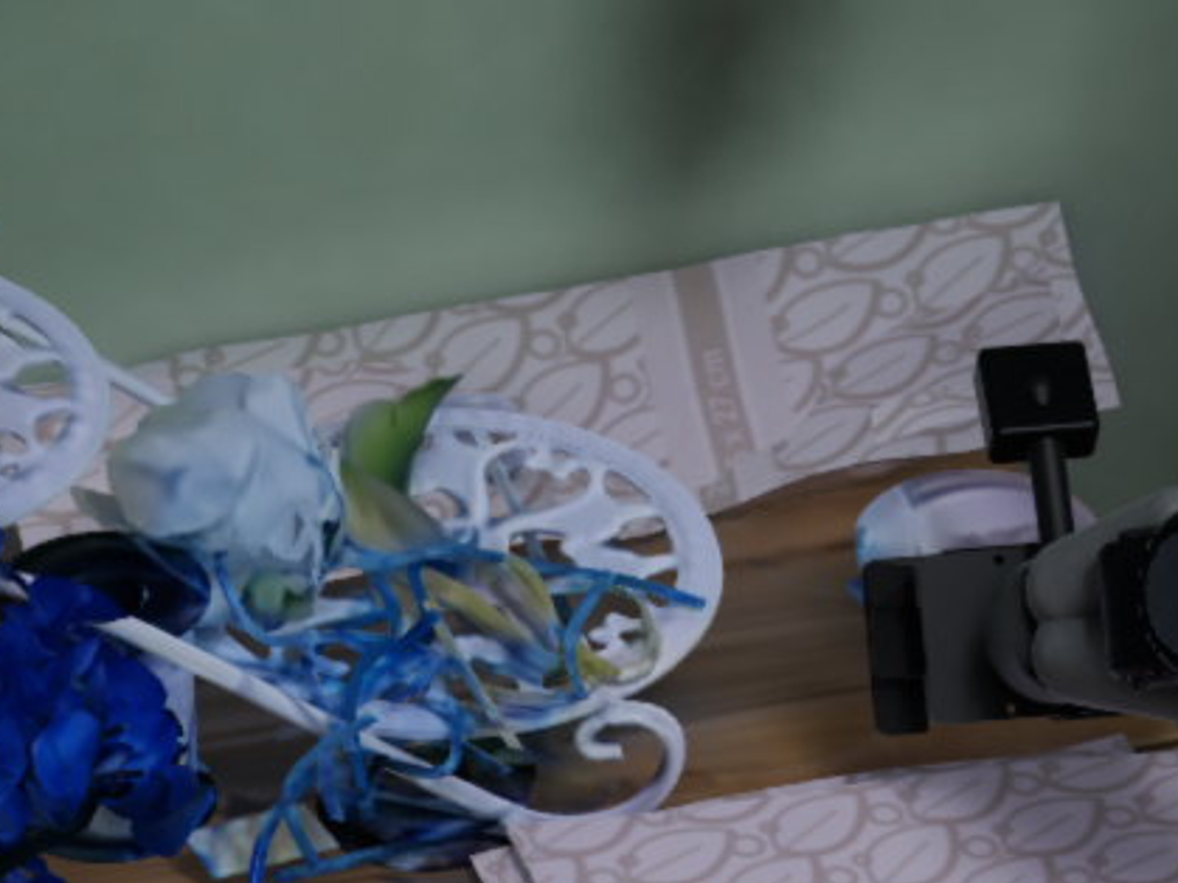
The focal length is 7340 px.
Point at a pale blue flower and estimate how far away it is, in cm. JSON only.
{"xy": [217, 473], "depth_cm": 282.5}
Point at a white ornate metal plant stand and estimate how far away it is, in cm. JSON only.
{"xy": [459, 428], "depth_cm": 296.0}
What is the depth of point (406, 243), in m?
3.02
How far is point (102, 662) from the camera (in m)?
2.69
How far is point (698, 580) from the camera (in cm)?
286.6
